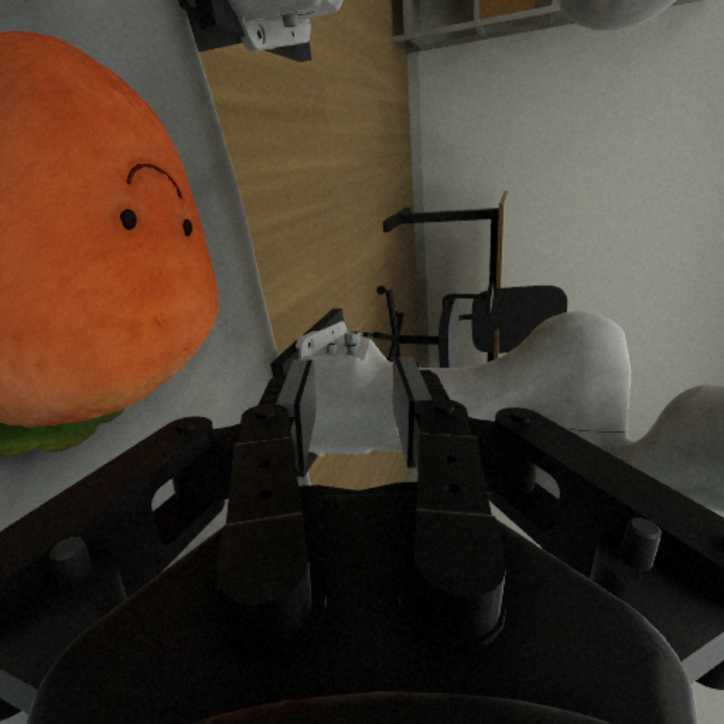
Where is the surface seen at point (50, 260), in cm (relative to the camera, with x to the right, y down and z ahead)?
(-13.6, -4.4, 19.2)

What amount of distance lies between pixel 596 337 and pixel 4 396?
0.481 meters

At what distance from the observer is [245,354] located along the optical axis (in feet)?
1.557

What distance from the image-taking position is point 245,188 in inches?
54.35

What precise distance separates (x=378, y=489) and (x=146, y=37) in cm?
40.3

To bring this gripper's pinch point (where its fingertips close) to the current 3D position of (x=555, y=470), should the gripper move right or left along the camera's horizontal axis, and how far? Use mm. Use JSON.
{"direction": "right", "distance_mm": 44}

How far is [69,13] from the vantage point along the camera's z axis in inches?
10.94

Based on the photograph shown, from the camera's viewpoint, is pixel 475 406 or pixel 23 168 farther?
pixel 475 406

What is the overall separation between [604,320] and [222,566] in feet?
1.649

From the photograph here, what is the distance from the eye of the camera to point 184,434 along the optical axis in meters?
0.105

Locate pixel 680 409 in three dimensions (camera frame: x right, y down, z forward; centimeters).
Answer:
(27.8, 4.1, 38.2)

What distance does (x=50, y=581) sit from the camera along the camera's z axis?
0.073 metres

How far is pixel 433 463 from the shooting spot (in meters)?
0.084

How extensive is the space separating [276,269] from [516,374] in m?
1.252

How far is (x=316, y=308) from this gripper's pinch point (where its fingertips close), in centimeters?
178.8

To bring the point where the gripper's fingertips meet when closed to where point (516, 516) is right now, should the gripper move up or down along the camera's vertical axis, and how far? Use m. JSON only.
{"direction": "down", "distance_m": 0.028}

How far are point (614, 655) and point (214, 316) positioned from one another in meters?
0.293

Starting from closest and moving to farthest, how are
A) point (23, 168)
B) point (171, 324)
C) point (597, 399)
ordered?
point (23, 168)
point (171, 324)
point (597, 399)

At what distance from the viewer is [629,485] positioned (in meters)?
0.085

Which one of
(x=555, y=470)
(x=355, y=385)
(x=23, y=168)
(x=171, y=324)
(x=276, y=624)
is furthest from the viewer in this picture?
(x=355, y=385)

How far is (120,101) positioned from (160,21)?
7.41 inches

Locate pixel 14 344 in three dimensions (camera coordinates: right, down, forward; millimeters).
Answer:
(-148, -8, 186)

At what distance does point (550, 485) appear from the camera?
46.4 centimetres

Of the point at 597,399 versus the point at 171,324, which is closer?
the point at 171,324

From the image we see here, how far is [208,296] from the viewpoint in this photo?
0.939ft

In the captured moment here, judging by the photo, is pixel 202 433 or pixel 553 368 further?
pixel 553 368

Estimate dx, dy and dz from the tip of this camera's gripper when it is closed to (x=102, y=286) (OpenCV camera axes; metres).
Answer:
(-0.121, -0.046, 0.056)
